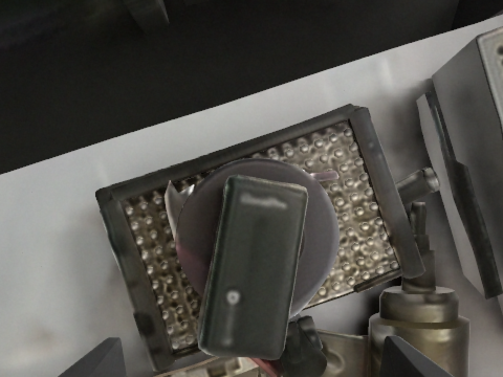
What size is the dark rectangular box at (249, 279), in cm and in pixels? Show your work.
Physical size ~ 7.4 cm
Edge pixels: (237, 357), (266, 179)
Size in the image = sqrt((266 - 237)**2 + (357 - 179)**2) = 180 px
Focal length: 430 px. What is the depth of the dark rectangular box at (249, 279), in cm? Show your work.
Depth = focal length * physical size / size in the image = 430 * 7.4 / 180 = 17.7 cm
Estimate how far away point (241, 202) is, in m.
0.18
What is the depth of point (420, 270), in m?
0.21
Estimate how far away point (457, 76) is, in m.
0.22
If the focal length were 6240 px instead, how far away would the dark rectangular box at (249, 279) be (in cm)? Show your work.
Depth = focal length * physical size / size in the image = 6240 * 7.4 / 180 = 256.5 cm
